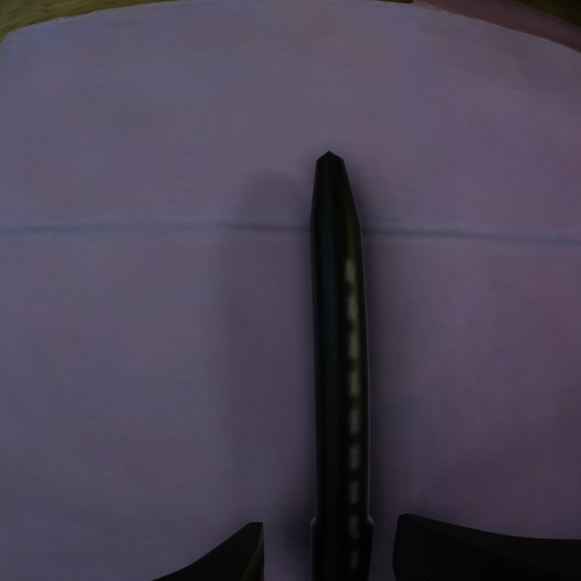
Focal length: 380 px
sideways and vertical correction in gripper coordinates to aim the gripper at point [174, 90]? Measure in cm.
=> left by 3.8cm, up by 10.7cm
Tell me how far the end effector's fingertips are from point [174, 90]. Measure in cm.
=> about 11.4cm
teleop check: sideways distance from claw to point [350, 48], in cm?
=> right by 0.9cm
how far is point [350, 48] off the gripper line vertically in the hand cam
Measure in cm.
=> up by 12.1cm
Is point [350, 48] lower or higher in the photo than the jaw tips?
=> higher
